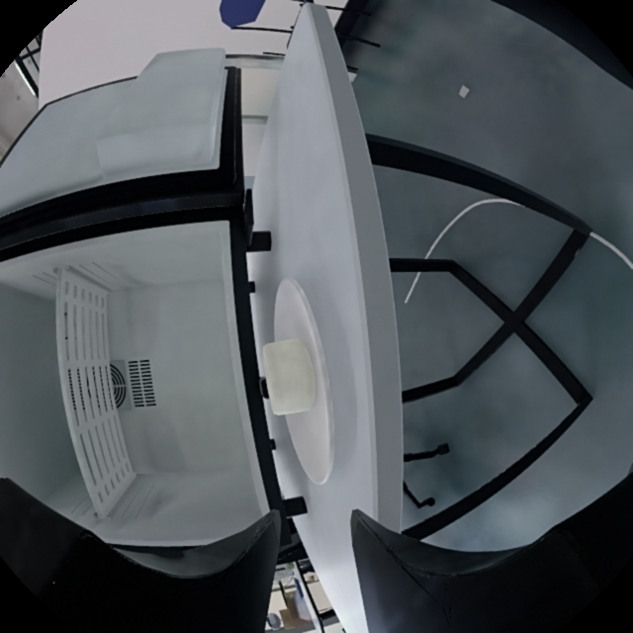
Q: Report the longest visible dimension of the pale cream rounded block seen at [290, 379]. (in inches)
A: About 2.1 inches.
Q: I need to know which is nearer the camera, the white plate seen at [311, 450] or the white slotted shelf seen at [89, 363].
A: The white plate, I think.
